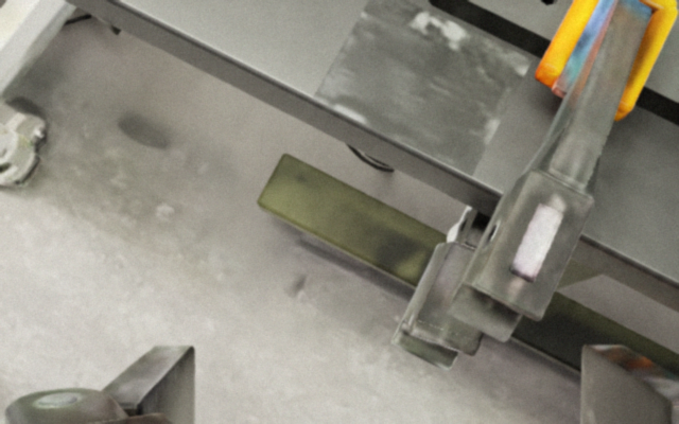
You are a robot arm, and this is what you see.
Tell me how to nudge the arm so it's aiming right at the point at (442, 267).
[a] right: 2.7 cm, up: 0.7 cm
[b] left: 2.7 cm, up: 0.7 cm
a
How much up-down offset separates the point at (372, 52) from the TCP's approach line in the tool frame?
[a] down: 7.6 cm
[b] up: 7.6 cm
b
distance left right from fingers to the point at (667, 106)?
[a] left: 8.8 cm
[b] right: 8.8 cm
b
If we only count the gripper's forward direction, how far is the point at (372, 52) from the fingertips?
[a] 6.4 cm
[b] 10.7 cm
[c] 29.5 cm
[d] 17.7 cm
b
